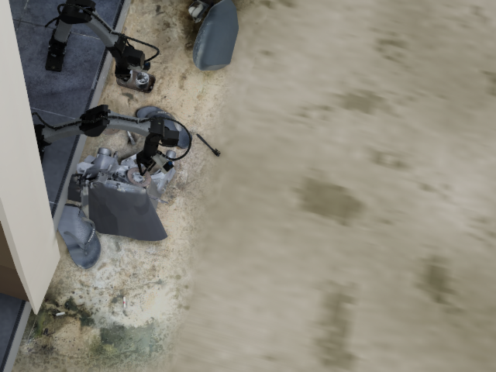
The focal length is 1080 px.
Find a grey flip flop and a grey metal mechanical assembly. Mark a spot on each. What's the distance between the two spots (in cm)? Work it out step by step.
Grey flip flop: pixel (76, 235), depth ≈ 449.5 cm
Grey metal mechanical assembly: pixel (115, 194), depth ≈ 431.7 cm
Gap across the image ≈ 25.3 cm
Depth gap = 449.5 - 431.7 = 17.8 cm
Total distance = sqrt(gap across the image^2 + depth gap^2) = sqrt(25.3^2 + 17.8^2) = 30.9 cm
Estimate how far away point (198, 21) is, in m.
4.778
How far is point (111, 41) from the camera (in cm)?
436.6
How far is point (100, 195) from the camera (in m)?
4.352
